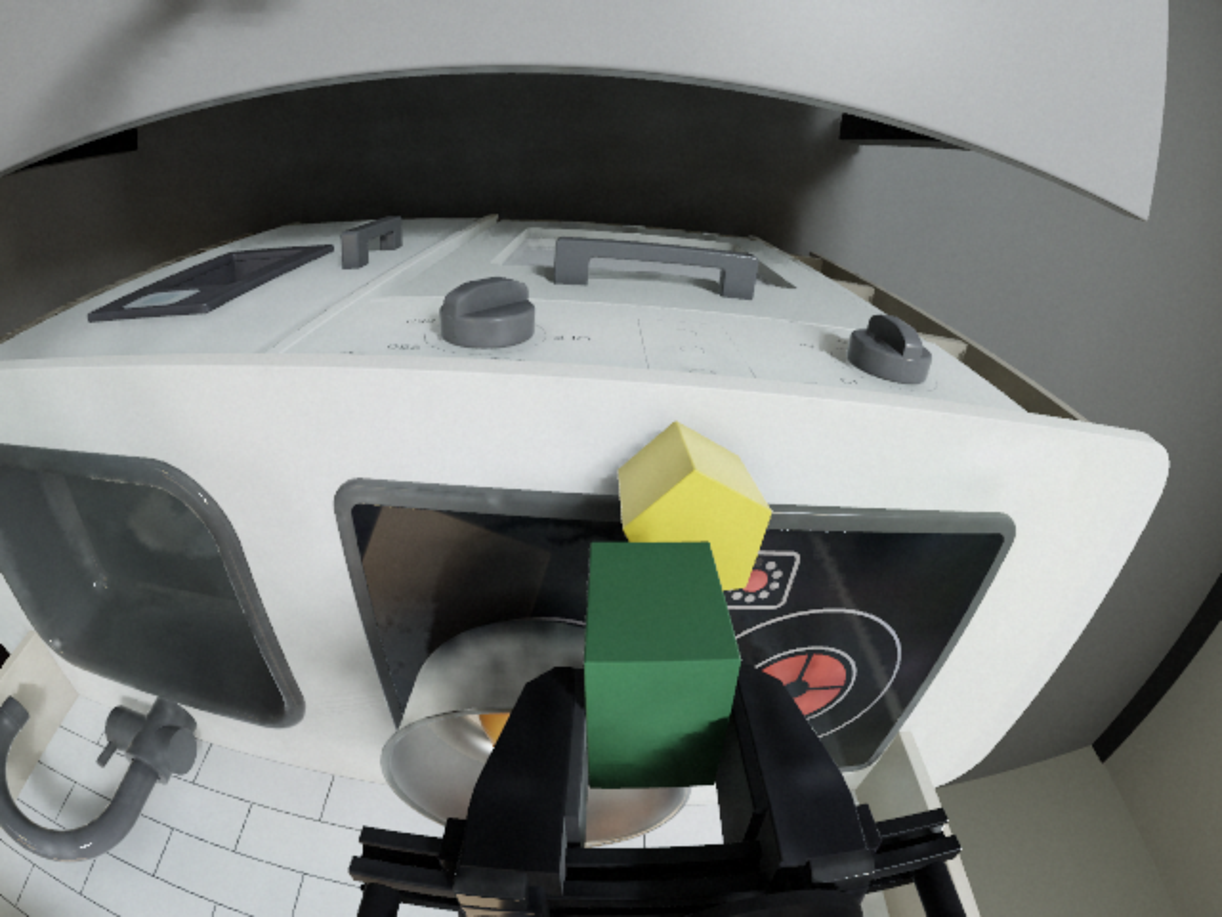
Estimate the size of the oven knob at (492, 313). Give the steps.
Actual size: about 3.7 cm
Edge pixels: (439, 313), (534, 313)
Size in pixels = 534 - 439 = 95 px
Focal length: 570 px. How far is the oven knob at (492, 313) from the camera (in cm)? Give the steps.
Depth = focal length * actual size / size in pixels = 570 * 3.7 / 95 = 22.2 cm
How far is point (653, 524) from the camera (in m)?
0.147
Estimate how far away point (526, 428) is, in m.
0.179
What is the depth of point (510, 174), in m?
0.625
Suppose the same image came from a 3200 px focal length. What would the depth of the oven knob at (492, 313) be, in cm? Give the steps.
Depth = focal length * actual size / size in pixels = 3200 * 3.7 / 95 = 124.6 cm
